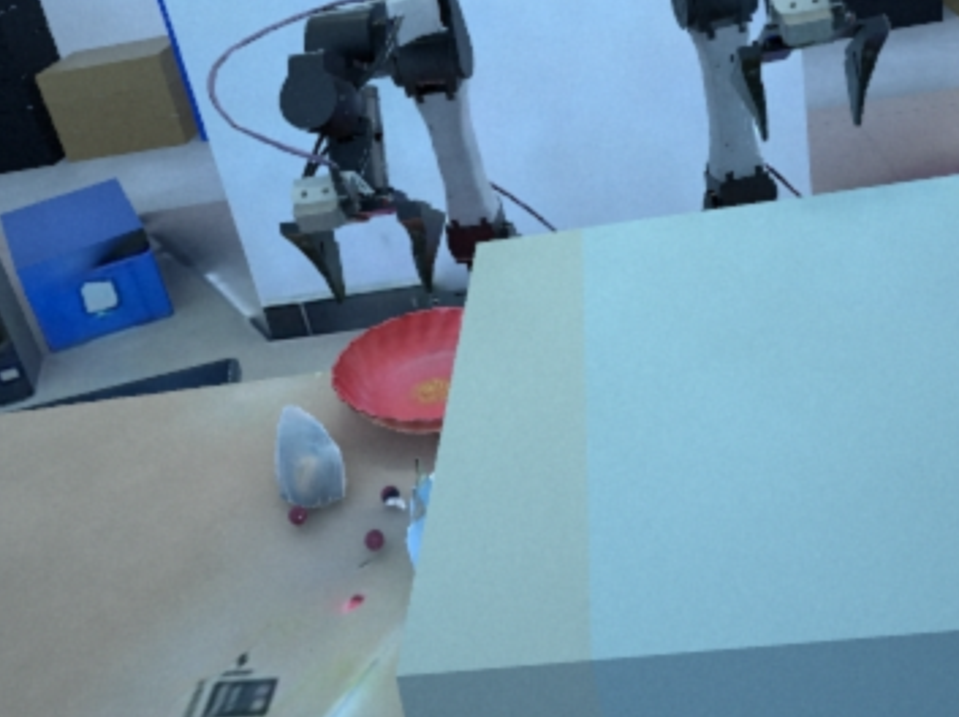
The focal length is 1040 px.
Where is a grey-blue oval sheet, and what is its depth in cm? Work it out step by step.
Position in the image: (308, 449)
Endpoints: (309, 415), (309, 507)
Apparent size = 507 − 415 = 92 px
True size ≈ 10.2 cm
Depth = focal length × true size ÷ apparent size = 1040 × 10.2 ÷ 92 = 115.3 cm
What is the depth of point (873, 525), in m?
0.567
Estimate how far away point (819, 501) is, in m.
0.592
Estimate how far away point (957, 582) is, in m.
0.521
